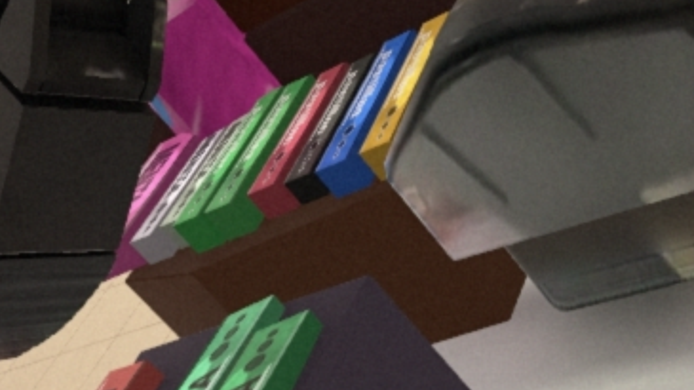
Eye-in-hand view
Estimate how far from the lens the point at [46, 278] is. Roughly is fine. Estimated at 0.21m.
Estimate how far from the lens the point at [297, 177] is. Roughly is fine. Estimated at 0.43m.
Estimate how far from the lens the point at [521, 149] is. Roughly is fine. Estimated at 0.34m.
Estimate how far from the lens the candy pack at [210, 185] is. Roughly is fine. Estimated at 0.47m.
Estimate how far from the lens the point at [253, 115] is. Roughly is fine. Estimated at 0.50m.
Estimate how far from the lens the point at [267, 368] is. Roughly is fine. Estimated at 0.34m.
